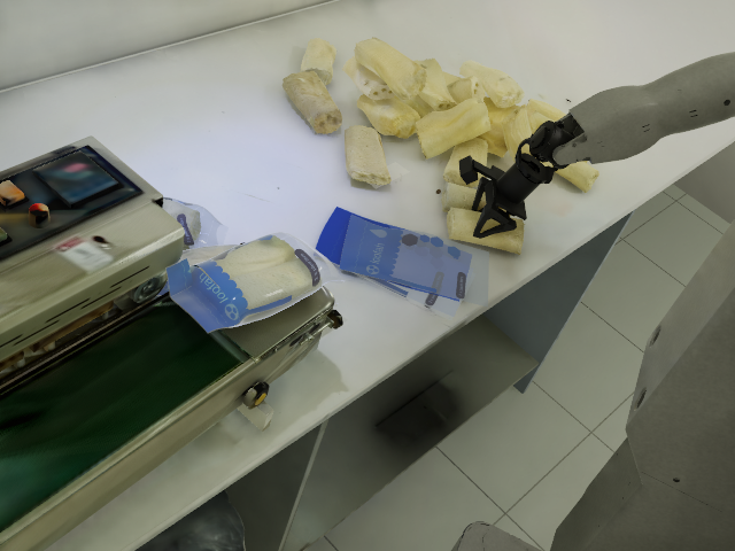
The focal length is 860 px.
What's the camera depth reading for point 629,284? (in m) 2.89m.
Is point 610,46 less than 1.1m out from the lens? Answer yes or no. No.
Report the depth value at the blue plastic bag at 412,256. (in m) 1.50m.
